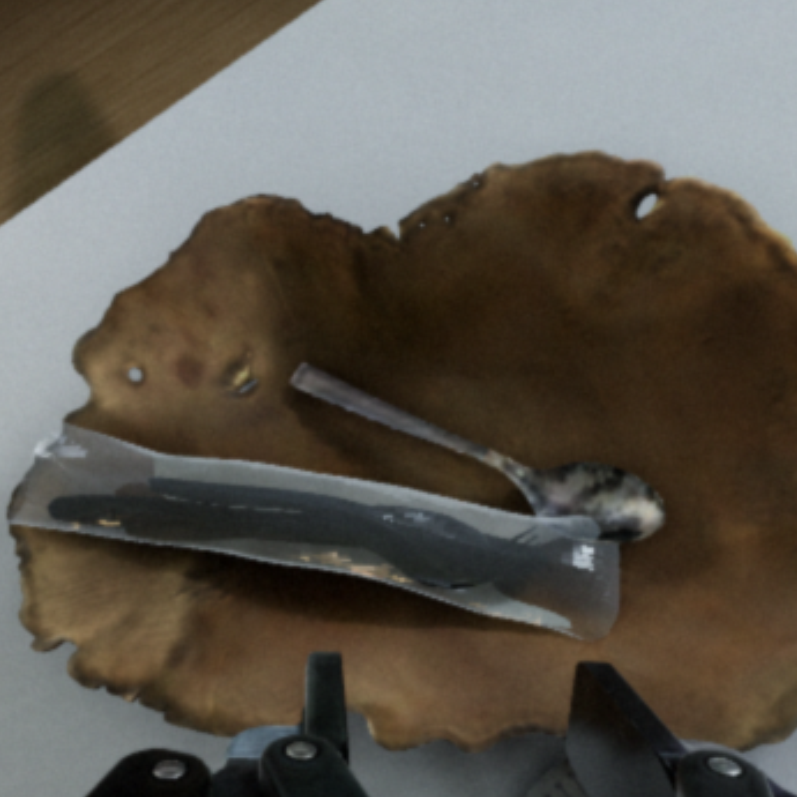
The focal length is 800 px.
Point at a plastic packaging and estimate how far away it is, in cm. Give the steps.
Position in the image: (155, 509)
Opposite edges: (28, 465), (618, 585)
Size in the image = sqrt((618 - 28)^2 + (585 - 465)^2) = 602 px
True size: about 22.1 cm
Depth = focal length * true size / size in the image = 800 * 22.1 / 602 = 29.4 cm
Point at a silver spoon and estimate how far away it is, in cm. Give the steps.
Position in the image: (555, 493)
Opposite edges: (298, 369), (660, 528)
Size in the image = sqrt((660 - 298)^2 + (528 - 369)^2) = 395 px
True size: about 16.2 cm
Depth = focal length * true size / size in the image = 800 * 16.2 / 395 = 32.8 cm
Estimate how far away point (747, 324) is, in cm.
28.8
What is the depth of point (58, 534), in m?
0.312
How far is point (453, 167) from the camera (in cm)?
40.3
